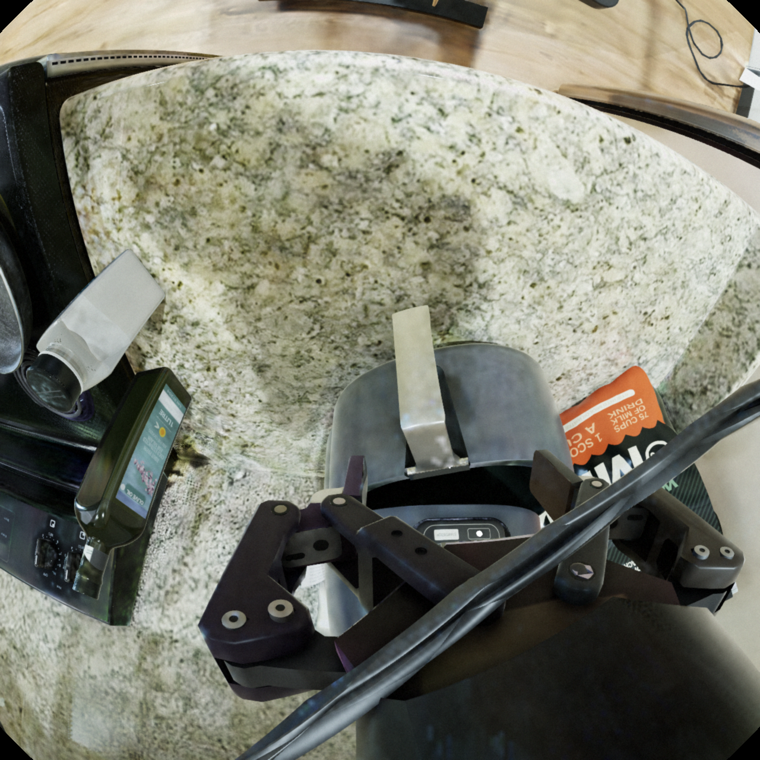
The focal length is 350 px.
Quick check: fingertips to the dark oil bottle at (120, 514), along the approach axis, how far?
10.3 centimetres
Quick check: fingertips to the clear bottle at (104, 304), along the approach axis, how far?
10.9 centimetres
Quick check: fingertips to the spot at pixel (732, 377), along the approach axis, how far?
13.7 centimetres
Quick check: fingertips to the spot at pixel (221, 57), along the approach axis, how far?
7.8 centimetres
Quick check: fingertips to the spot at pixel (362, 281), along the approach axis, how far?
19.6 centimetres
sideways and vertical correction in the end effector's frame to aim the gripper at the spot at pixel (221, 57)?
left 16.3 centimetres, up 29.6 centimetres
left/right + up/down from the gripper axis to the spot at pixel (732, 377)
right 42.1 centimetres, up 1.8 centimetres
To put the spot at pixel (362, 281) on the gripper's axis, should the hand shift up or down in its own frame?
up
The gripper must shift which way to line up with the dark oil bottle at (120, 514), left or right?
left
